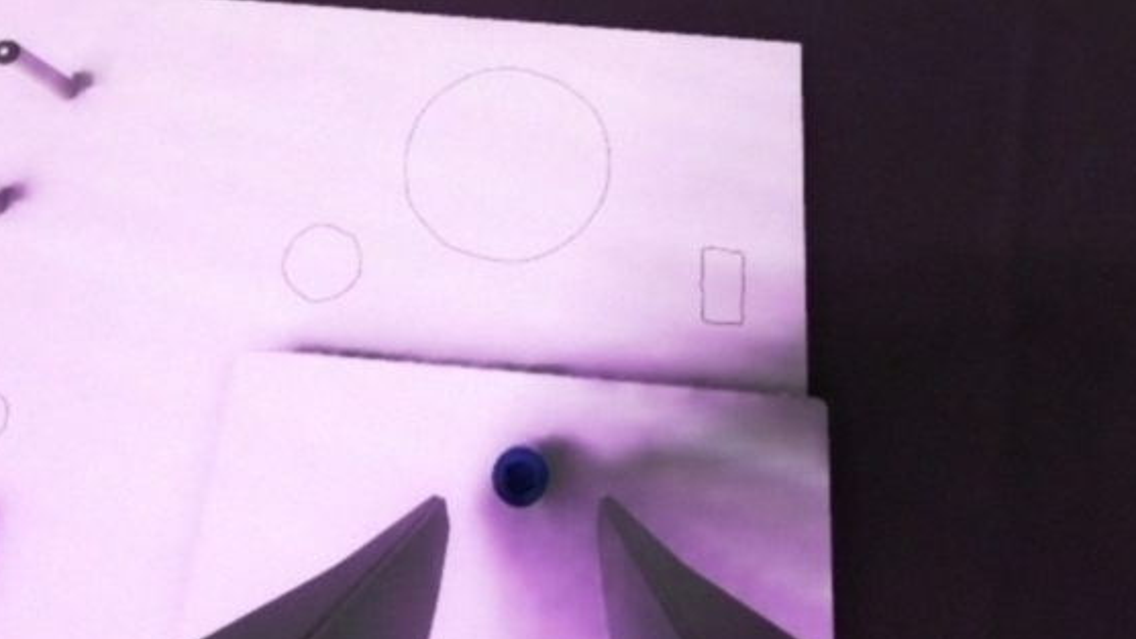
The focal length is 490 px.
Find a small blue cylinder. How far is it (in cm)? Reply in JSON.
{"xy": [521, 468], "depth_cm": 10.9}
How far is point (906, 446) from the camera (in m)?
0.139
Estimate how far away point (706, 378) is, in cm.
13.6
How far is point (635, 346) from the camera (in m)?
0.138
